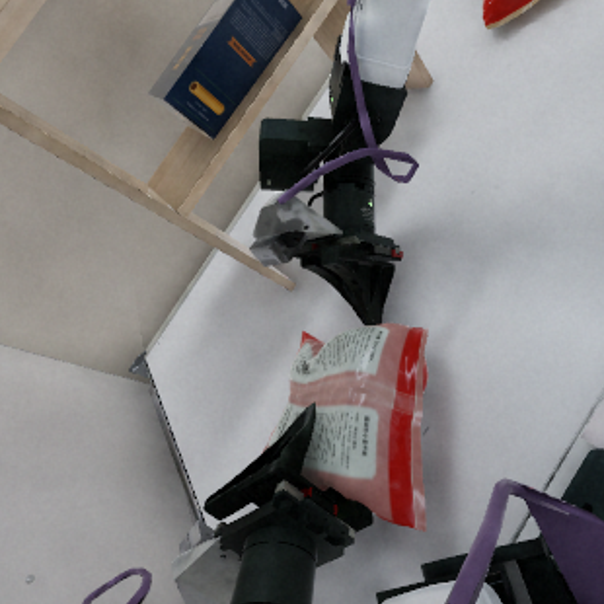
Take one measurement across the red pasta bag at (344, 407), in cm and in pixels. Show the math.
True span: about 13.7 cm
Edges: (343, 496), (345, 331)
Span in the image = sqrt((345 - 343)^2 + (496 - 331)^2) = 165 px
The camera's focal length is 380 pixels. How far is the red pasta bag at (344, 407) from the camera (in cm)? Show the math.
Distance = focal length * true span / span in the image = 380 * 13.7 / 165 = 31.6 cm
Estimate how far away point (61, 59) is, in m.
0.590
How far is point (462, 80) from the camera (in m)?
0.557
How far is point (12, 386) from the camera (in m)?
0.590
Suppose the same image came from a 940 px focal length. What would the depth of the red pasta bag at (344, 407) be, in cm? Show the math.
Distance = focal length * true span / span in the image = 940 * 13.7 / 165 = 78.0 cm
